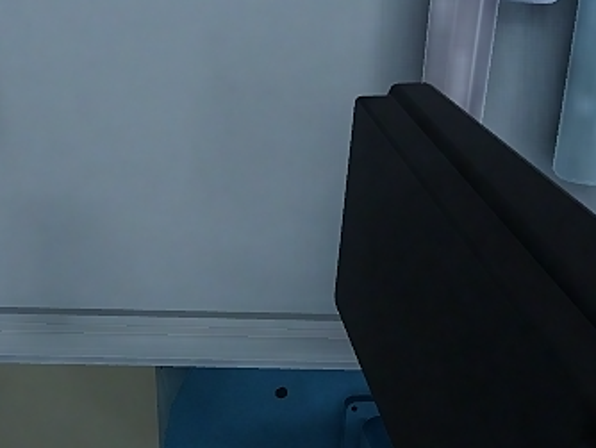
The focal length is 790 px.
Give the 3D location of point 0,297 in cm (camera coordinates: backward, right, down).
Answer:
(-12.3, -4.8, 1.2)

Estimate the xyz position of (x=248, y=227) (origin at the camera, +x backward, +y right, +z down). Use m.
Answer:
(-0.127, -0.008, 0.001)

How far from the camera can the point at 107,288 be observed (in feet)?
0.413

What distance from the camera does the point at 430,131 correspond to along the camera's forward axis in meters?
0.064

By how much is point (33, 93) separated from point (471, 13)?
0.208ft

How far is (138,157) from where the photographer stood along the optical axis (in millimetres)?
120

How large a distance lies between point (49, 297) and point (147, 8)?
0.049m

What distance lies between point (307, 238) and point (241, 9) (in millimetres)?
38

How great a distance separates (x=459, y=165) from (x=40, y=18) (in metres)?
0.075

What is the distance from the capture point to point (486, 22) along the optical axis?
114 mm

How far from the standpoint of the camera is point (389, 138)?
0.063 m

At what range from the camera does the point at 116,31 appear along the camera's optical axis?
112mm

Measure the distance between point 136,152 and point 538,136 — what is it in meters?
0.063

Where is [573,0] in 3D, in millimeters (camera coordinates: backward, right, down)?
(-125, 40, -33)

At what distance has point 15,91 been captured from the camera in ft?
0.368

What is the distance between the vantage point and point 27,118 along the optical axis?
11.4 cm

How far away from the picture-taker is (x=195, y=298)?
0.425 ft
